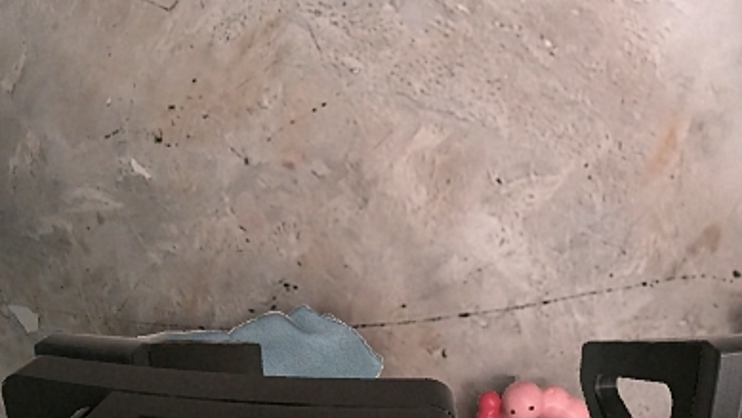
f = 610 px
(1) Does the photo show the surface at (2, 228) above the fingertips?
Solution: Yes
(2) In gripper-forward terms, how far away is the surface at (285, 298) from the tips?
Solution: 8.6 cm
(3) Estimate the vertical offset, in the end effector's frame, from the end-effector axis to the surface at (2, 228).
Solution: Up: 1.8 cm
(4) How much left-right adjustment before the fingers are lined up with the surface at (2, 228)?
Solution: Left: 20.2 cm
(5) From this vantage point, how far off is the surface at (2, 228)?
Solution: 25.3 cm
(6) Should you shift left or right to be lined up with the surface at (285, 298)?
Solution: Left
